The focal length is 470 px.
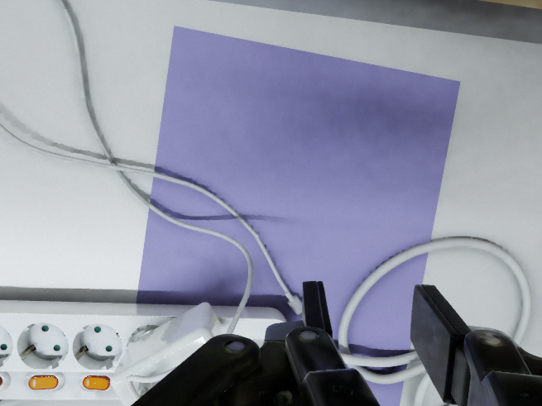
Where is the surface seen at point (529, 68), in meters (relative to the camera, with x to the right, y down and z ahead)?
(0.240, -0.125, 0.441)

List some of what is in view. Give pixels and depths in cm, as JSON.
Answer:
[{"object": "thin white cable", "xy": [294, 299], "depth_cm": 42.0}]

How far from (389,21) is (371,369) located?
1.051ft

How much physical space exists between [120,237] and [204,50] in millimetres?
177

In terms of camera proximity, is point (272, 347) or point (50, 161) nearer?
point (272, 347)

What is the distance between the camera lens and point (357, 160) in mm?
427

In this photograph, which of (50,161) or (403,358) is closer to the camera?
(50,161)

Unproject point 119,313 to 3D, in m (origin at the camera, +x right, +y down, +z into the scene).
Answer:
(-0.122, 0.090, 0.376)

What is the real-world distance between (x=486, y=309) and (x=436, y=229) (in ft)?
0.315

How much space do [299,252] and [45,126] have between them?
0.243 metres

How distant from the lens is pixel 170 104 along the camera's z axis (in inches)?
15.94

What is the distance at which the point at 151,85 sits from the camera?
15.87 inches

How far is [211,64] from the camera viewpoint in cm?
40.6

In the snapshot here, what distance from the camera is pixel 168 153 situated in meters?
0.407

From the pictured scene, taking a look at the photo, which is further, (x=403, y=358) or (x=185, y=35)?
(x=403, y=358)

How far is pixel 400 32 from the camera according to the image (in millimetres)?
425

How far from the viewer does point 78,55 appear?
1.266ft

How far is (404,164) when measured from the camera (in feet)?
1.420
